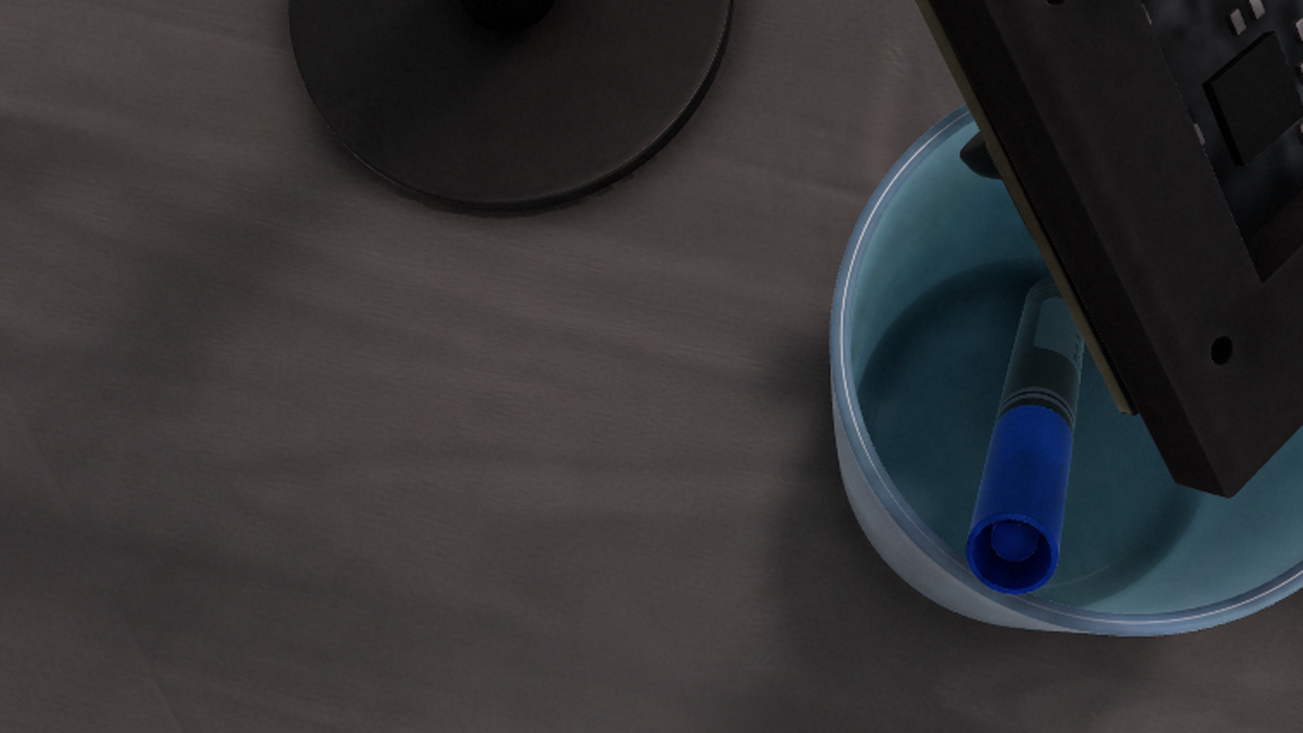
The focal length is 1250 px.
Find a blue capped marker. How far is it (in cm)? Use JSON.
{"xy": [1038, 373], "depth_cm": 23.7}
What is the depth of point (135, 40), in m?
0.344
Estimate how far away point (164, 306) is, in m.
0.332
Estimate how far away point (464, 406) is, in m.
0.322
